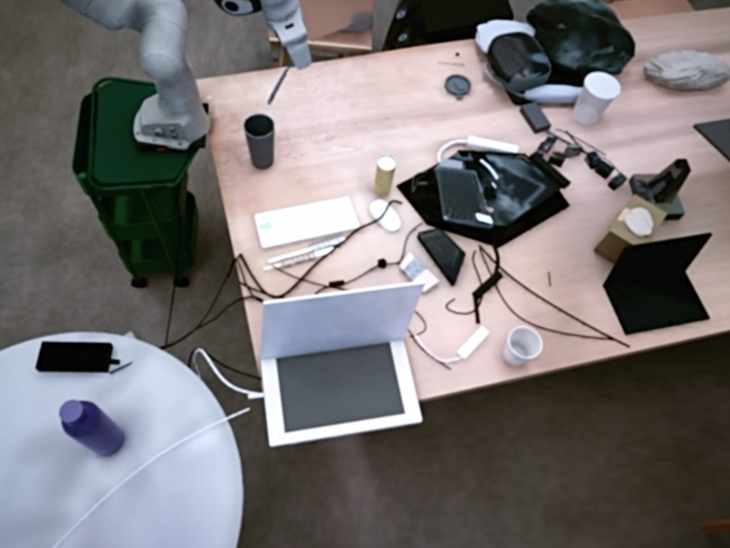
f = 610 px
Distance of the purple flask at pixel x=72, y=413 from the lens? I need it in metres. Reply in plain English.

The purple flask at pixel x=72, y=413 is at a depth of 1.16 m.

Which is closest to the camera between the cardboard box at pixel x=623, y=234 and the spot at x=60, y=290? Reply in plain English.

Between the cardboard box at pixel x=623, y=234 and the spot at x=60, y=290, the one closer to the camera is the cardboard box at pixel x=623, y=234.

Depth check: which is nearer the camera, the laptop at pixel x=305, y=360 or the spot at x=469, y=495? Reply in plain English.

Looking at the laptop at pixel x=305, y=360 and the spot at x=469, y=495, what sits nearer the lens is the laptop at pixel x=305, y=360.

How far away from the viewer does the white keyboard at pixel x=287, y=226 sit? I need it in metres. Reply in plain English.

The camera is separated from the white keyboard at pixel x=287, y=226 by 1.68 m.

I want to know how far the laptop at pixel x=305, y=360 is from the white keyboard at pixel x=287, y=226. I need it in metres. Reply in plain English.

Measured in 3D, the distance from the laptop at pixel x=305, y=360 to the white keyboard at pixel x=287, y=226 is 0.40 m.

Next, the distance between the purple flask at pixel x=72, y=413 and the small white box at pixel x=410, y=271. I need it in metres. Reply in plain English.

As the crow flies, the purple flask at pixel x=72, y=413 to the small white box at pixel x=410, y=271 is 0.88 m.

